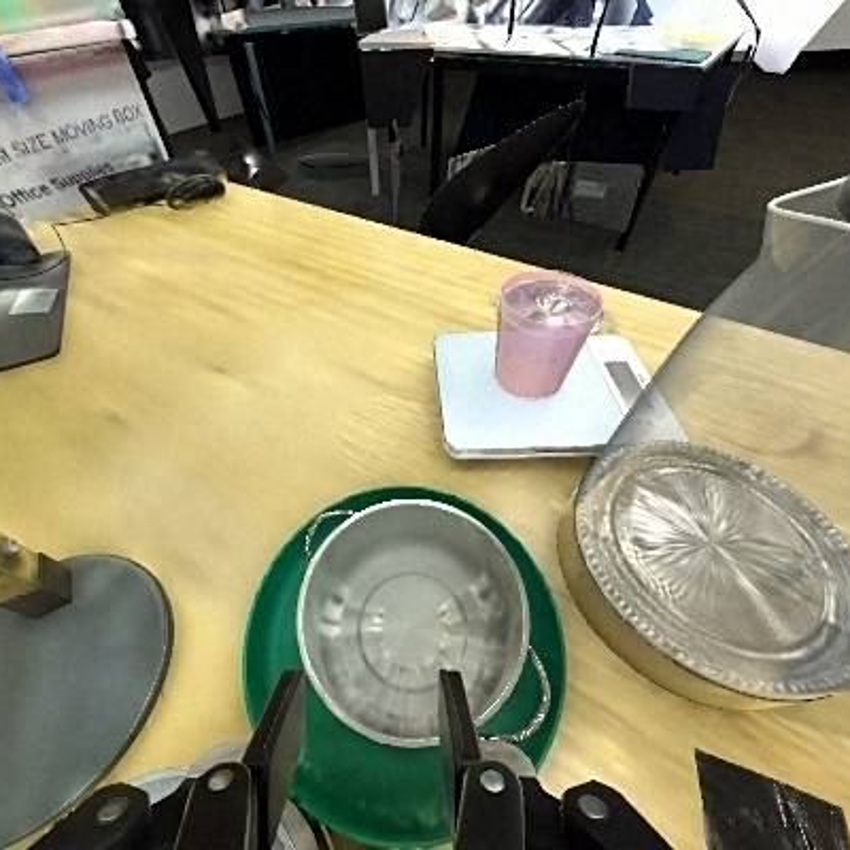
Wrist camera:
Prompt: right of the claw: the silver metal pot at column 417, row 572? Return a boolean.
Response: true

Prompt: How far forward is the pink translucent cup at column 540, row 302, measured from the fingertips along where the gripper points, in cm?
Response: 20.6

Prompt: How much should the hand move in the plane normal to the approach direction to point right at the desk lamp at column 43, row 700, in cm?
Response: 19.3 left, then 6.7 down

Prompt: Point column 190, row 513 or point column 194, row 364 — which is the hand nearer to?
Response: point column 190, row 513

Prompt: How far is the silver metal pot at column 417, row 572 in front of your fingers, counting only the gripper's forward direction, in cm?
Response: 14.1

Prompt: How far ahead, along the approach direction, is the desk lamp at column 43, row 700 from the gripper fingers, in cm?
Response: 9.6

